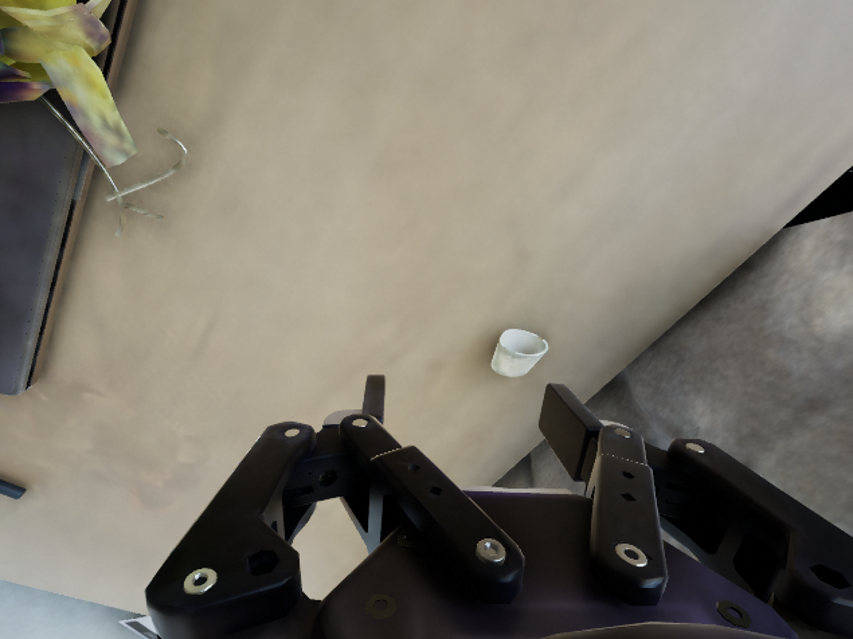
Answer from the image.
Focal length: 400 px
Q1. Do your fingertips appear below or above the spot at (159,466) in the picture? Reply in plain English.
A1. The fingertips appear above the spot at (159,466) in the picture.

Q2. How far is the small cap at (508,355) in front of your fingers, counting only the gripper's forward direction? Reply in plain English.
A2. For the fingertips to be even with the small cap at (508,355), the arm must advance 1.7 in.

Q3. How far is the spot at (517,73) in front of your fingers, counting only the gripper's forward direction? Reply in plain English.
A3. For the fingertips to be even with the spot at (517,73), the arm must advance 1.5 in.

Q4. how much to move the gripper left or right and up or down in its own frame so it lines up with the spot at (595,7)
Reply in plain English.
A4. In gripper coordinates, pointing the fingers straight at the spot at (595,7) calls for a shift of 2.0 in to the right and 5.8 in up.

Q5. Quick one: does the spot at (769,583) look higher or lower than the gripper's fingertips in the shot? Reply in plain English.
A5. In the shot, the spot at (769,583) appears lower than the gripper's fingertips.

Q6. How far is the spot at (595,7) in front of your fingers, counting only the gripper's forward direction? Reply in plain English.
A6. For the fingertips to be even with the spot at (595,7), the arm must advance 1.2 in.

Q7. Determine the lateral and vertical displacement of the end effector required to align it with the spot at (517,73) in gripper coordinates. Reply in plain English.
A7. To line the gripper up with the spot at (517,73) in its own frame, it should move 0.9 in to the right and 5.0 in up.

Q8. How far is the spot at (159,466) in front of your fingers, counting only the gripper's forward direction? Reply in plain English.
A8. For the fingertips to be even with the spot at (159,466), the arm must advance 4.2 in.

